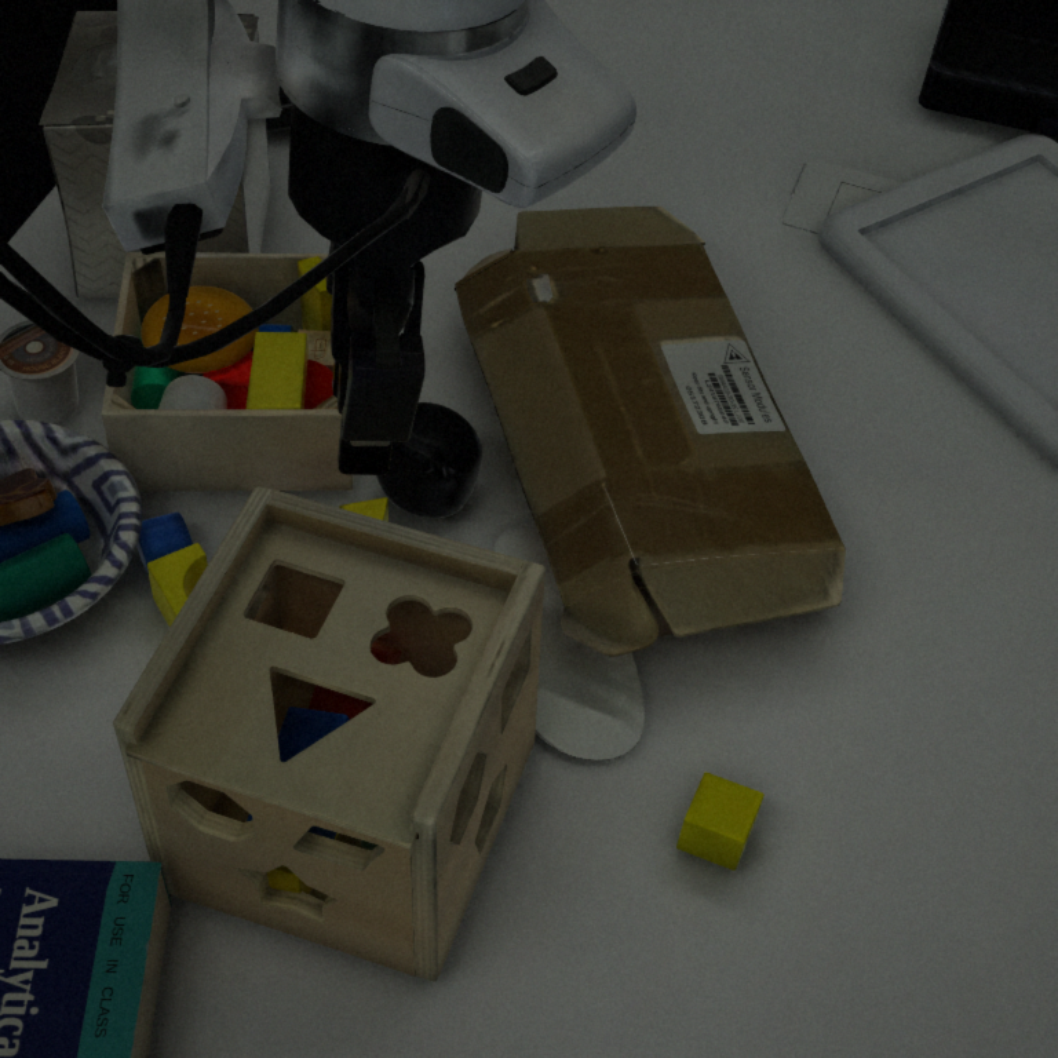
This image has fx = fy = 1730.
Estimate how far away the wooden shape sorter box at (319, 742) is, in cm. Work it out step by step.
Real size ~ 19.4 cm
Edge pixels: (259, 924), (393, 523)
Size in the image = sqrt((393 - 259)**2 + (924 - 523)**2) = 423 px
Depth = focal length * real size / size in the image = 1730 * 19.4 / 423 = 79.3 cm
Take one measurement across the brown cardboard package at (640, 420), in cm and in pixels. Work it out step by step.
Real size ~ 15.4 cm
Edge pixels: (512, 462), (765, 381)
Size in the image = sqrt((765 - 512)**2 + (462 - 381)**2) = 266 px
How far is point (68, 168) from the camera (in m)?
0.989
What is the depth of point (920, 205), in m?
1.136
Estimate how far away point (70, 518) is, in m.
0.913
